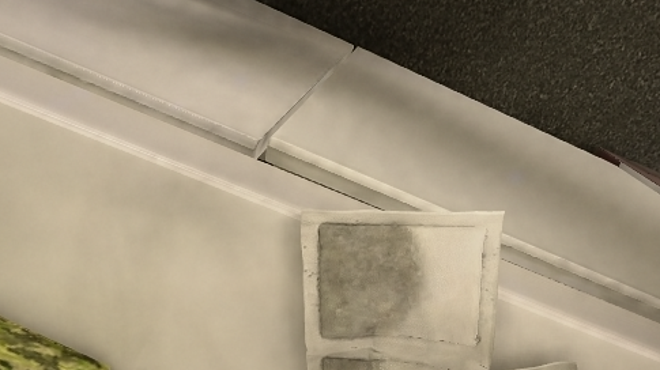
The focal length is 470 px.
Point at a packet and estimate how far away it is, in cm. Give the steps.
Position in the image: (438, 268)
Endpoints: (306, 346), (493, 348)
Size in the image = √((493 - 306)² + (348 - 346)²) = 187 px
True size ≈ 7.6 cm
Distance from the camera = focal length × true size / size in the image = 470 × 7.6 / 187 = 19.1 cm
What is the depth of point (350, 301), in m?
0.183
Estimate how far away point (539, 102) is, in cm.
107.9
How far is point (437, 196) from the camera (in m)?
0.268
